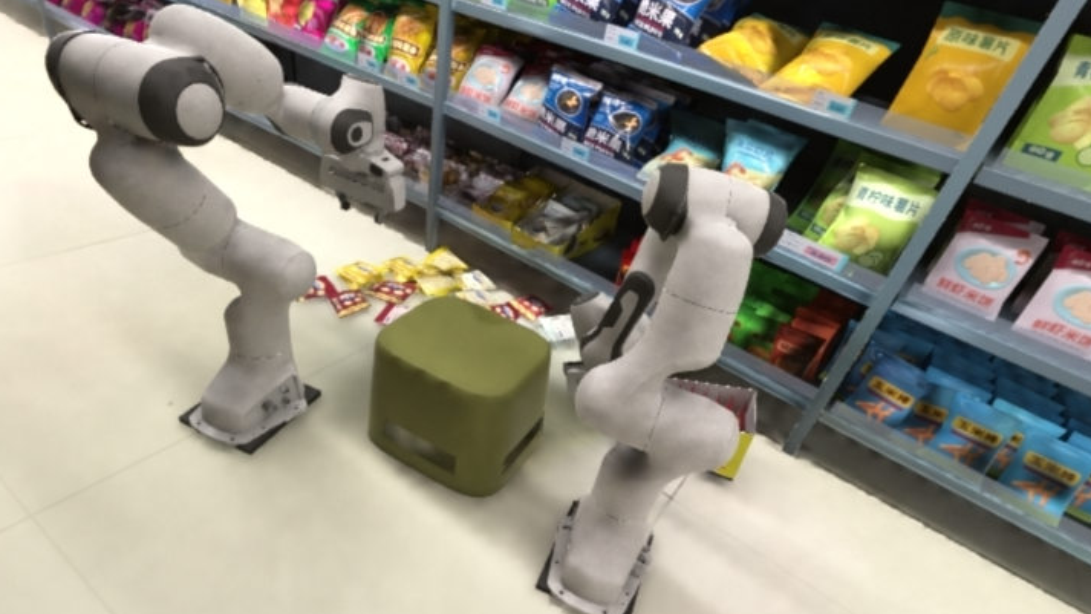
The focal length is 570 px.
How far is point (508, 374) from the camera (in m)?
1.035
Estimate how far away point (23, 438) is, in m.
1.027
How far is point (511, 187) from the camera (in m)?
1.709
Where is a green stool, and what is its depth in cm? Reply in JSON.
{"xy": [478, 409], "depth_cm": 99.2}
